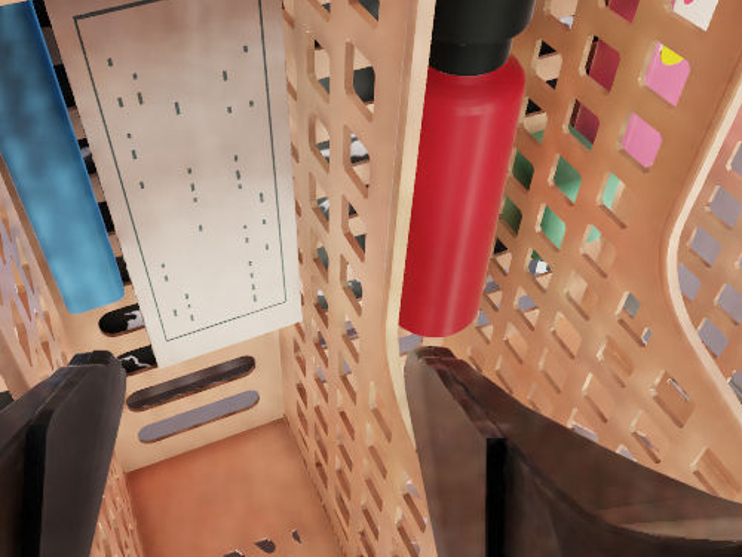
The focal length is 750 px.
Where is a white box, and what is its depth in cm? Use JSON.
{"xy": [131, 51], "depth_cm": 14.3}
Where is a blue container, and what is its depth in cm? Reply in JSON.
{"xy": [43, 162], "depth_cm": 18.4}
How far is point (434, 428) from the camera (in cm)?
12.4
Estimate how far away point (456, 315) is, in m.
0.274
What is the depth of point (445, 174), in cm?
22.5
